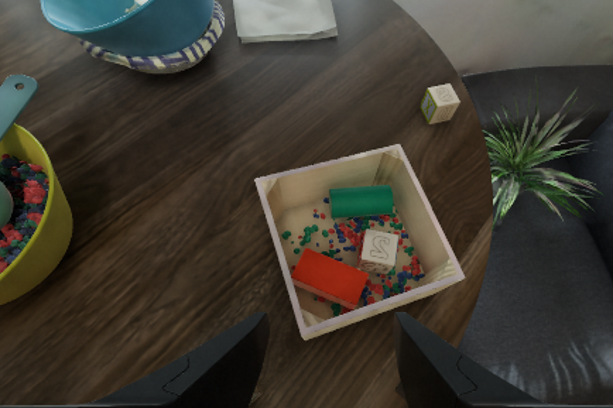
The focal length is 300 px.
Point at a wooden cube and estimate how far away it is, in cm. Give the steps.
Pixel: (445, 98)
Endpoints: (431, 87), (448, 119)
Size in pixels = √((448 - 431)² + (119 - 87)²) = 36 px
True size ≈ 4.2 cm
Depth = focal length · true size / size in pixels = 300 · 4.2 / 36 = 35.0 cm
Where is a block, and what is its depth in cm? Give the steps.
Pixel: (386, 247)
Endpoints: (374, 270), (382, 231)
Size in pixels = √((382 - 374)² + (270 - 231)²) = 40 px
True size ≈ 3.6 cm
Depth = focal length · true size / size in pixels = 300 · 3.6 / 40 = 27.0 cm
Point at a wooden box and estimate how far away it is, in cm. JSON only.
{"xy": [301, 184], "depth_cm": 27.1}
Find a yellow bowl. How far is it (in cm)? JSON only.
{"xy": [31, 257], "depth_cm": 21.6}
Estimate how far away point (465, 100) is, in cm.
38.3
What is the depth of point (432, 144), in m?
0.354
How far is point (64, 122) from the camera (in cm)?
31.9
